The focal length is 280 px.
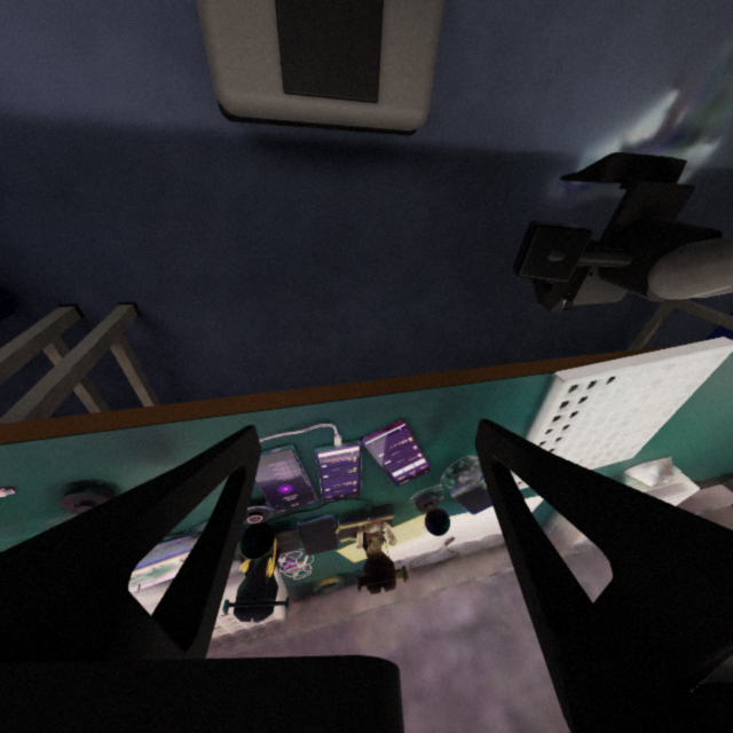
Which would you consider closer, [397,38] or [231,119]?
[397,38]

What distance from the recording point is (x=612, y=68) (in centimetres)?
85.0

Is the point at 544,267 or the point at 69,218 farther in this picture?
the point at 69,218

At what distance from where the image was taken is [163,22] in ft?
2.00

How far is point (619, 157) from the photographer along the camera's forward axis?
226 millimetres

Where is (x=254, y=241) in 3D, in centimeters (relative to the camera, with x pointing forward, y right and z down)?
(90.2, -36.0, -40.5)

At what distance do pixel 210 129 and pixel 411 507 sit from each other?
1.06 m

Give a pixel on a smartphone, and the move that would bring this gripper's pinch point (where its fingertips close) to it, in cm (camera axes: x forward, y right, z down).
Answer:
(336, 479), offset (35.3, -5.1, 16.1)

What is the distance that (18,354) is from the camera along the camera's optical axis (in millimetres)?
694

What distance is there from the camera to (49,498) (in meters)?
0.36

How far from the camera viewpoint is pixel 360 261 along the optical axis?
102.2cm

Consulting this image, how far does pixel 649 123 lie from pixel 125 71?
158.0cm

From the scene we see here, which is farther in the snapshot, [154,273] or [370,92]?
[154,273]

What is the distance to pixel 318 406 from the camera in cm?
37.1

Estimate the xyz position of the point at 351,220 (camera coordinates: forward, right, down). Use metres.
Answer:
(0.932, -0.052, -0.487)

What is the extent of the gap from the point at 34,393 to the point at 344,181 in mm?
925

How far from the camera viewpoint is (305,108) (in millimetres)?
597

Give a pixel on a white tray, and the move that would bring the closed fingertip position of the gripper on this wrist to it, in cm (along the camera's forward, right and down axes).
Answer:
(643, 396), offset (42.2, 53.1, 3.1)

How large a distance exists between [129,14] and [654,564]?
3.609 ft
